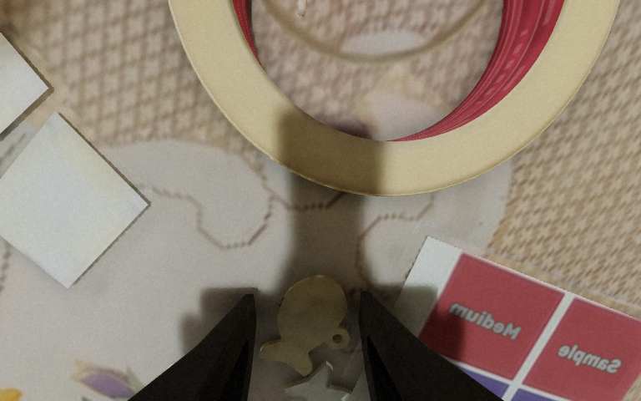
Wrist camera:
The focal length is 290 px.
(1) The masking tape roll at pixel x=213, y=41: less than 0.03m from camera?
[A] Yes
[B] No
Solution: B
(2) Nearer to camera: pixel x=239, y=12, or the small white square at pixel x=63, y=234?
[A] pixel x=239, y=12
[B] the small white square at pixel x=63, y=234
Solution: A
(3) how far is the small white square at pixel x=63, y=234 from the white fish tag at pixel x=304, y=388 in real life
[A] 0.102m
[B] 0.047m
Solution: A
